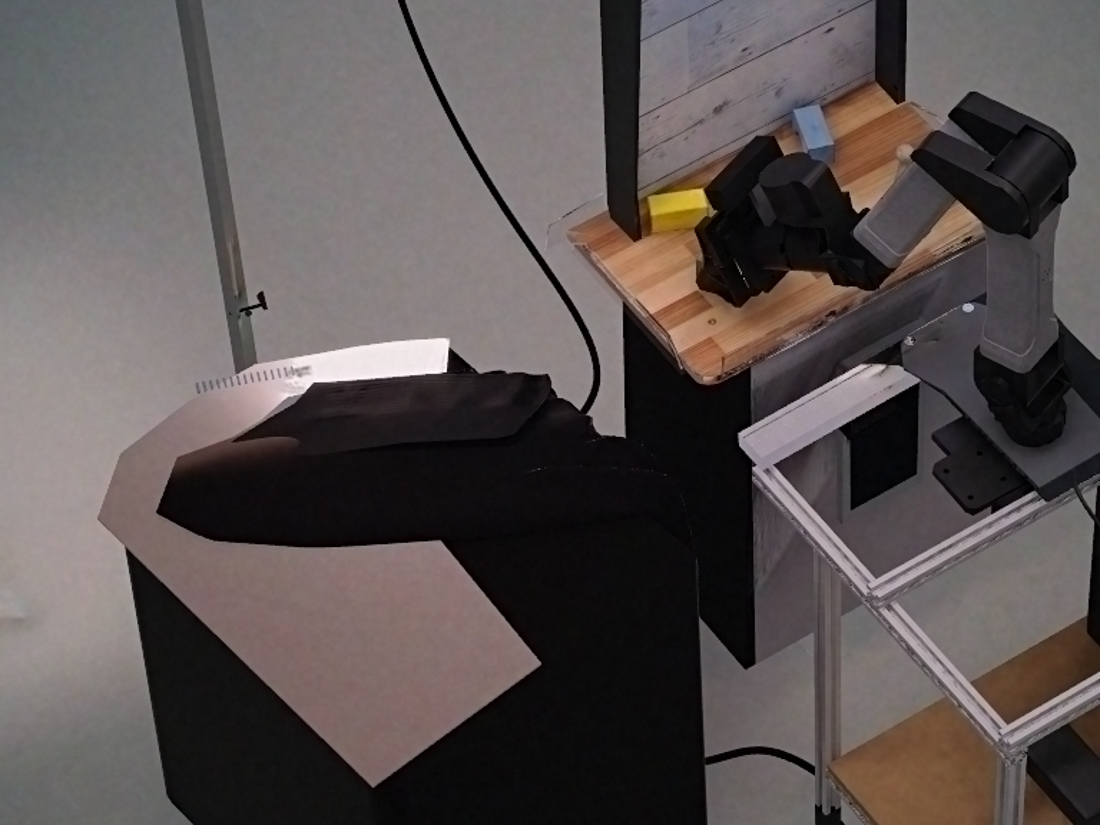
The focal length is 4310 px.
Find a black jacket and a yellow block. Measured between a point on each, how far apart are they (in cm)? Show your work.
Black jacket: at (504, 473), depth ≈ 429.1 cm
Yellow block: at (672, 215), depth ≈ 443.9 cm
Difference in the image plane ≈ 31.4 cm
Depth difference = 443.9 - 429.1 = 14.8 cm
Straight-line distance = √(difference in the image plane² + depth difference²) = √(31.4² + 14.8²) = 34.7 cm
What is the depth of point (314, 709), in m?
4.15
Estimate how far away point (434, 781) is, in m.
4.16
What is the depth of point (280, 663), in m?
4.19
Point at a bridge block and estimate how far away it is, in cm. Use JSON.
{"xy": [821, 139], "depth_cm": 449.0}
